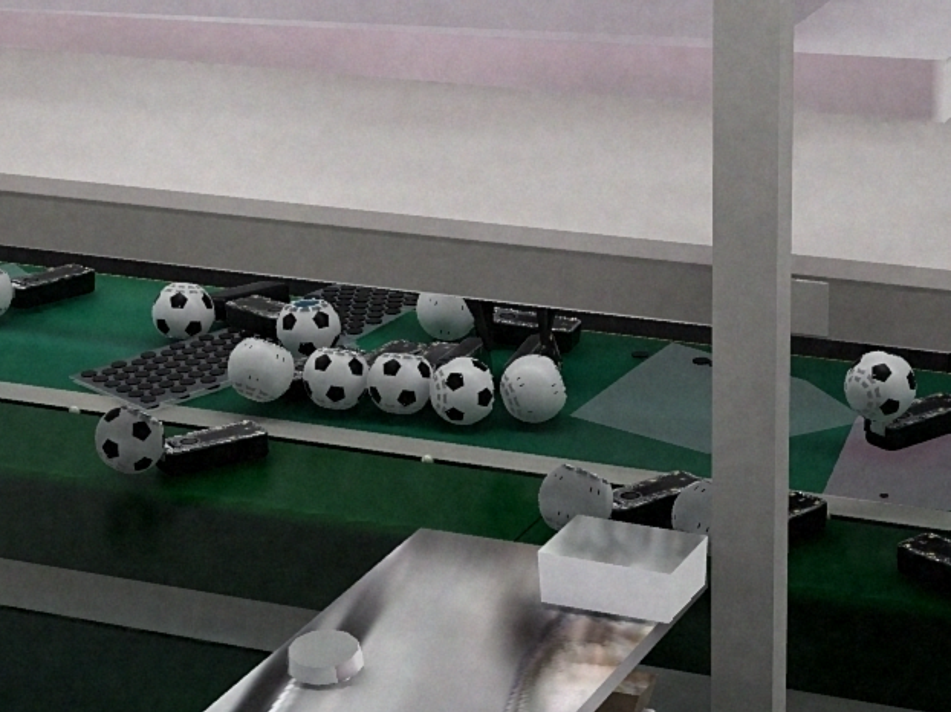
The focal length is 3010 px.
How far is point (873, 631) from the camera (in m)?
2.457
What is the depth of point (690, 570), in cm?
172.6
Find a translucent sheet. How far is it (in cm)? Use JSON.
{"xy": [856, 465], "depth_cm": 278.9}
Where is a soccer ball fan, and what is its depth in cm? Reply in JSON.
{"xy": [116, 430], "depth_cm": 278.9}
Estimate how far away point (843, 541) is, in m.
2.634
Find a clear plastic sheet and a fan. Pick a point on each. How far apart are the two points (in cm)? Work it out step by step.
Clear plastic sheet: at (665, 411), depth ≈ 294.3 cm
Fan: at (523, 373), depth ≈ 290.0 cm
Difference across the image ≈ 14.6 cm
Depth difference = 294.3 - 290.0 = 4.3 cm
Distance = √(difference across the image² + depth difference²) = √(14.6² + 4.3²) = 15.2 cm
